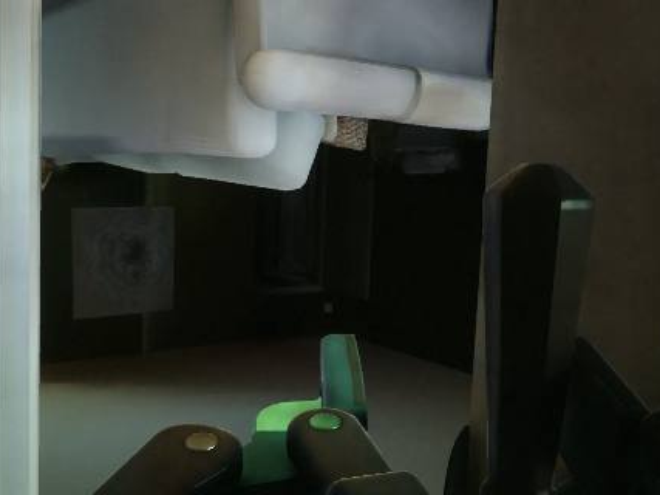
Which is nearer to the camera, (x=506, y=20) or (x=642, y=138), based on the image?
(x=642, y=138)

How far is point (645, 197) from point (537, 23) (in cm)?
5.7

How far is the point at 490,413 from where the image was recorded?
0.158 metres

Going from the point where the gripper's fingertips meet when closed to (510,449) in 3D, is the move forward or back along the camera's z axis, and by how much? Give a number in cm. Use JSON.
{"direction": "back", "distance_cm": 1.9}

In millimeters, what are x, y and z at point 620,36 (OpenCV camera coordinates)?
(71, -52, 198)

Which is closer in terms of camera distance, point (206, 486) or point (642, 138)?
point (206, 486)

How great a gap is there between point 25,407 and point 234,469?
34.86 inches

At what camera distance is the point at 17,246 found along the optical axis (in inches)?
35.22

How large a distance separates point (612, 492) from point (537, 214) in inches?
1.94

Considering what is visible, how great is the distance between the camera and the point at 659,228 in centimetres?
19.2

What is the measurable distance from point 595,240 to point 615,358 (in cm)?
3.0

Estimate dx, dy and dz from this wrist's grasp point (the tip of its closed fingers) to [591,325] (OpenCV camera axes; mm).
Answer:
(41, -7, 35)

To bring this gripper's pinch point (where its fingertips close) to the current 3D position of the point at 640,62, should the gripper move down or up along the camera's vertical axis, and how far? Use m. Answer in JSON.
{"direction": "up", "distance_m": 0.071}

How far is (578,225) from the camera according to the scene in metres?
0.147

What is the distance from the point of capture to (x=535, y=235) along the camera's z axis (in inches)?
5.73

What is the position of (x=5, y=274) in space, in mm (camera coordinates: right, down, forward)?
(-358, 30, 890)

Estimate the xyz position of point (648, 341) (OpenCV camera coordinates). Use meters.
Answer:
(0.077, 0.023, 0.195)

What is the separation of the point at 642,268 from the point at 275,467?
0.117 metres

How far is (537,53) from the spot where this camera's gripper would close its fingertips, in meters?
0.096

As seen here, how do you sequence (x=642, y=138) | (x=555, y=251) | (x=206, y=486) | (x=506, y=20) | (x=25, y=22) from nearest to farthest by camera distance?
(x=206, y=486) < (x=555, y=251) < (x=642, y=138) < (x=506, y=20) < (x=25, y=22)

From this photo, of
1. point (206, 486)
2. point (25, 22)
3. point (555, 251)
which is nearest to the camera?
point (206, 486)

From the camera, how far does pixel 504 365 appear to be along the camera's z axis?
0.497ft

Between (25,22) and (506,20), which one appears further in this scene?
(25,22)

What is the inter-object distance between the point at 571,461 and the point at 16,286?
842 mm

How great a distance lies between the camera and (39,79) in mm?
899

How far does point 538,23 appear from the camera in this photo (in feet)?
0.712

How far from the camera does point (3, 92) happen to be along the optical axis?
34.15 inches
